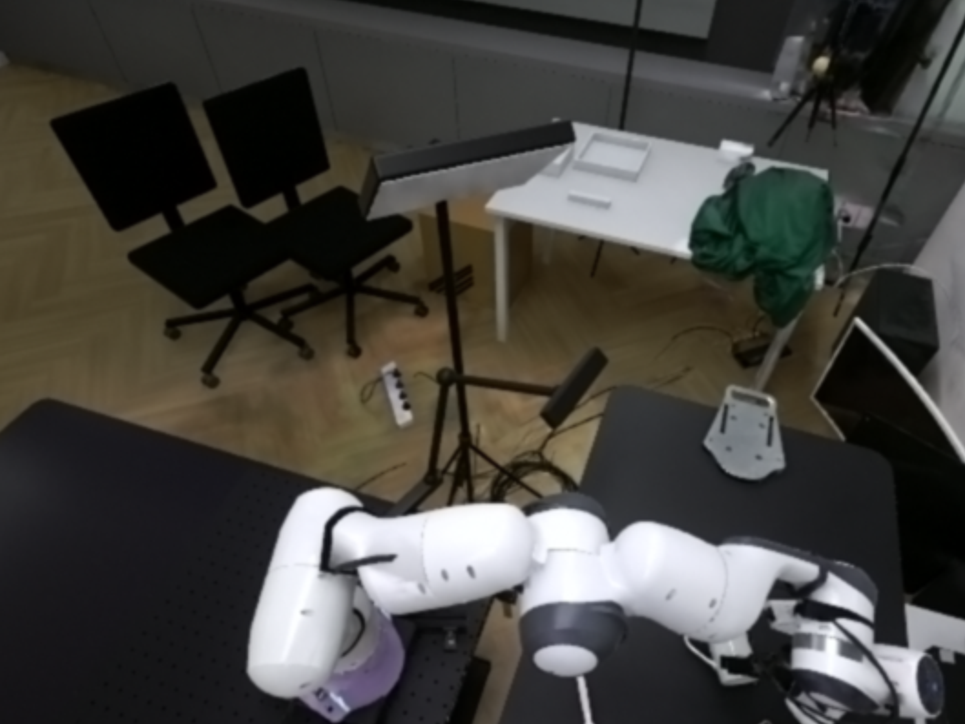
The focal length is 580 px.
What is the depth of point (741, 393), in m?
1.509
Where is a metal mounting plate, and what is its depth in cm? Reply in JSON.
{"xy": [728, 455], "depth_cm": 137.3}
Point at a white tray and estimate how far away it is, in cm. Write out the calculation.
Pixel: (593, 154)
Edge pixels: (580, 149), (645, 162)
Span in pixels = sqrt((645 - 580)^2 + (162 - 149)^2) = 66 px
True span ≈ 27.9 cm
Depth = focal length * true span / span in pixels = 580 * 27.9 / 66 = 245.2 cm
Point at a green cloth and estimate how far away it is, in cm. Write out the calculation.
Pixel: (783, 237)
Edge pixels: (734, 280), (813, 174)
Span in pixels = sqrt((813 - 734)^2 + (280 - 174)^2) = 132 px
True span ≈ 45.6 cm
Depth = focal length * true span / span in pixels = 580 * 45.6 / 132 = 200.4 cm
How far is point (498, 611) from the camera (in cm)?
187.1
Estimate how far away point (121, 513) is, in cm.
123.2
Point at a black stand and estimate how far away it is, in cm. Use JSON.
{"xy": [522, 146], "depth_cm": 93.1}
